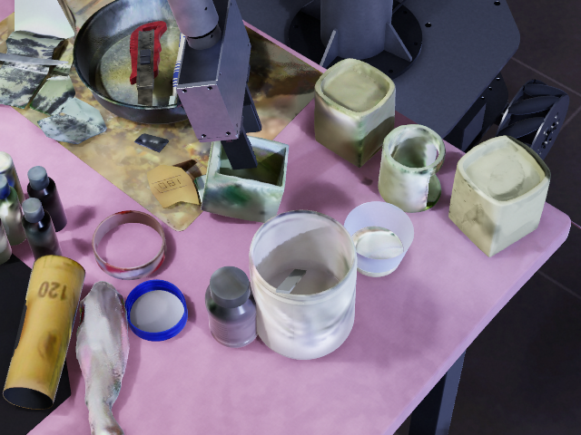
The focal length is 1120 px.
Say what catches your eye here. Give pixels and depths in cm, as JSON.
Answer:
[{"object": "large white container", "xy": [321, 254], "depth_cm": 122.3}, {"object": "pale yellow block", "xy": [491, 177], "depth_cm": 124.1}, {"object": "orange sandpaper scrap", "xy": [175, 188], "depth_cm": 133.8}, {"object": "pale square block", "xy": [352, 125], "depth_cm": 130.8}, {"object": "white plastic bag", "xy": [100, 317], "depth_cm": 119.7}, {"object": "grey capped bottle", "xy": [244, 327], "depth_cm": 117.9}]

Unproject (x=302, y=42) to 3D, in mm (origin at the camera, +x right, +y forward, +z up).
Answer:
(23, 2091, 327)

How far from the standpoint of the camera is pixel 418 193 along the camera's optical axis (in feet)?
4.24

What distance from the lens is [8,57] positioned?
4.803 ft

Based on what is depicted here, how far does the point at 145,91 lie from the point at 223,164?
0.15 m

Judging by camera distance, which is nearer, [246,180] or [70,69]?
[246,180]

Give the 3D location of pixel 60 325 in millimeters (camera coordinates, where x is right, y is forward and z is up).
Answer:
(-241, 1176, -114)

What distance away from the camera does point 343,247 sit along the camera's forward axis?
3.871 ft

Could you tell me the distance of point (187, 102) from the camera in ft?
3.75

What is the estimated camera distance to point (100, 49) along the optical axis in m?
1.48

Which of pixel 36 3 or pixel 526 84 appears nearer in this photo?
pixel 36 3

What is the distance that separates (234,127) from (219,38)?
0.09 meters

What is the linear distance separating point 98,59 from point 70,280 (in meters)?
0.39

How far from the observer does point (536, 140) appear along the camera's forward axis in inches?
85.33

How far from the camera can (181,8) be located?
43.64 inches

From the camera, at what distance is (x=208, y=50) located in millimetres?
1152

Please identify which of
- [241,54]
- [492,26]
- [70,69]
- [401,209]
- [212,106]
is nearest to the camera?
[212,106]

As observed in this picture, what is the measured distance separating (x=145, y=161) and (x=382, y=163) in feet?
0.96
